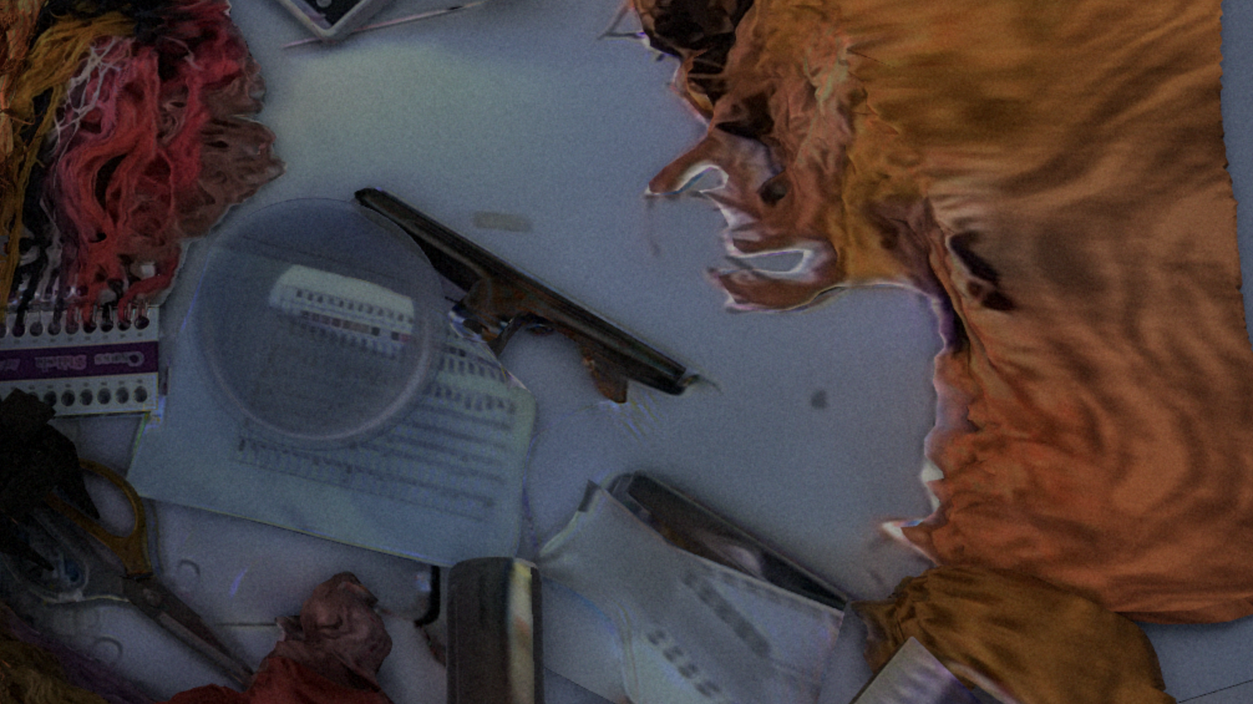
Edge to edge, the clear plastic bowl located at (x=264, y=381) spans 20.3 cm.
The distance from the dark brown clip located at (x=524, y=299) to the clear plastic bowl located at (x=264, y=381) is 21.3 cm.
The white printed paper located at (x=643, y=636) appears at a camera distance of 101.5 cm.
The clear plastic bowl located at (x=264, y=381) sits 110.5 cm from the camera.
